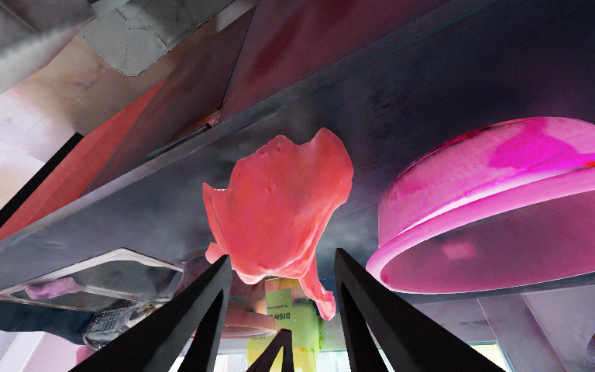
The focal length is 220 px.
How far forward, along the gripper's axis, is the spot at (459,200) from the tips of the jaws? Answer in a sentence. Along where the gripper points, the separation between its tips and the spot at (459,200) is 86 mm.
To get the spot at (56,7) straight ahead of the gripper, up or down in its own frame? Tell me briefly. It's up in the gripper's frame.
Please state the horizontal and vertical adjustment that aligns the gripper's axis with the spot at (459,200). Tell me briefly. Move 158 mm right and 20 mm down.
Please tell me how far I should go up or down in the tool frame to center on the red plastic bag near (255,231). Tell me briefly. You'd move 28 mm down.
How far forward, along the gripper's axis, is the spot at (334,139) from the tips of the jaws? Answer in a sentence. Along where the gripper points, the separation between its tips and the spot at (334,139) is 153 mm.
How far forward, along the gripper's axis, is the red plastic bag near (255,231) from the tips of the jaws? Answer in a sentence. Along where the gripper points, the separation between its tips and the red plastic bag near (255,231) is 59 mm.
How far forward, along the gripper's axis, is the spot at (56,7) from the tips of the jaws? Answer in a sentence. Along where the gripper points, the separation between its tips and the spot at (56,7) is 277 mm.
